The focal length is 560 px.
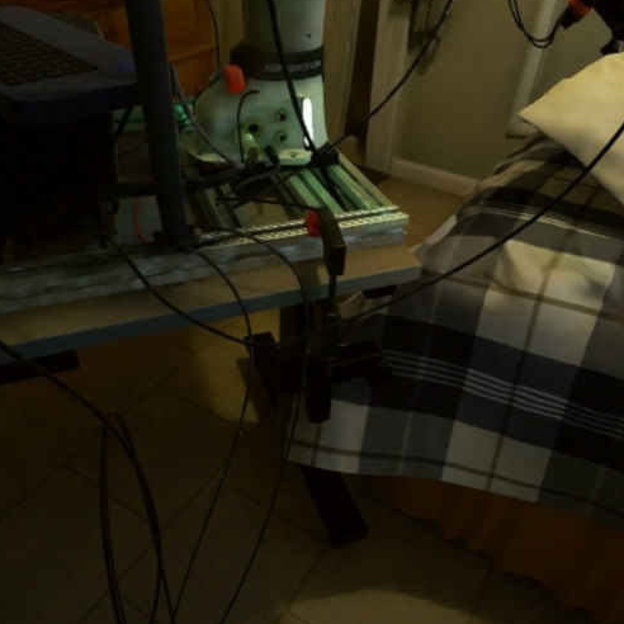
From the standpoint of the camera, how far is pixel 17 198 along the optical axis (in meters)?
0.674

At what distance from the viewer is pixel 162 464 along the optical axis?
1.317m

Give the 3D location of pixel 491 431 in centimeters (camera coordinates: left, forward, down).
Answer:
(-28.7, 89.0, 19.2)

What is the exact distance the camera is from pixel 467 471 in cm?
92.7

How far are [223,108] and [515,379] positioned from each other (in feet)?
1.893

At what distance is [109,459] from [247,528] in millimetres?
379

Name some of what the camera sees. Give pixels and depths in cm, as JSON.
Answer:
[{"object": "keyboard", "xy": [19, 58], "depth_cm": 58.5}]

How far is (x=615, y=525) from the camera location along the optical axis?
86.0cm

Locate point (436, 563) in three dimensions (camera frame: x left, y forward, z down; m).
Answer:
(-0.258, 1.147, 0.519)

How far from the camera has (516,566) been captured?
1108 mm

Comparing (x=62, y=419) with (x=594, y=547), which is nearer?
(x=594, y=547)

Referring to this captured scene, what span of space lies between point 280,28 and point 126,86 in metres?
0.272

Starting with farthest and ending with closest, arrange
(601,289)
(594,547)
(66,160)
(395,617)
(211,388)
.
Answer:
1. (211,388)
2. (395,617)
3. (594,547)
4. (601,289)
5. (66,160)

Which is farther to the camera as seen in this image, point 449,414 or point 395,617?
point 395,617

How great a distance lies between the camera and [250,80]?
30.14 inches

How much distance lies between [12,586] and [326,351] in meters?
0.865

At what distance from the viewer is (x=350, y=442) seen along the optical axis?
0.904 m

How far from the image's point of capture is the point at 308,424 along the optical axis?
0.927m
